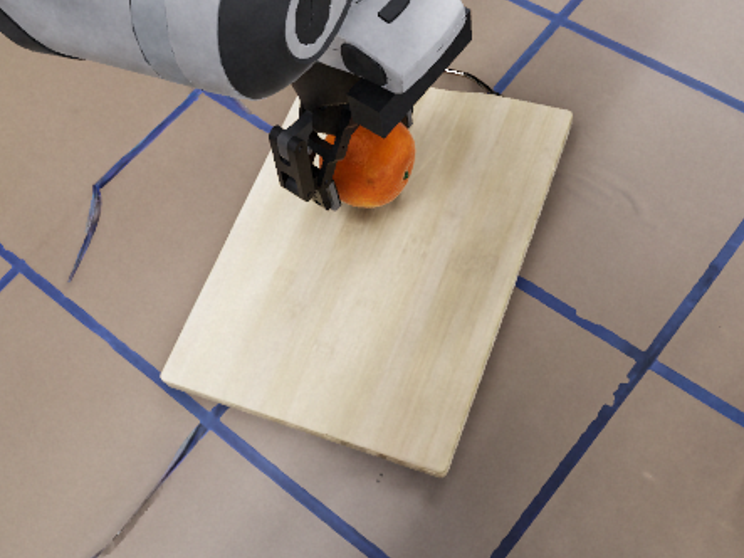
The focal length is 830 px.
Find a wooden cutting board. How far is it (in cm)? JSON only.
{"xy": [303, 340], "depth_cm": 64.9}
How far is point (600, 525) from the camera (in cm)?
58.2
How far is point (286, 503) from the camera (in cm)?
62.0
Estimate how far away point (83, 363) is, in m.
0.691
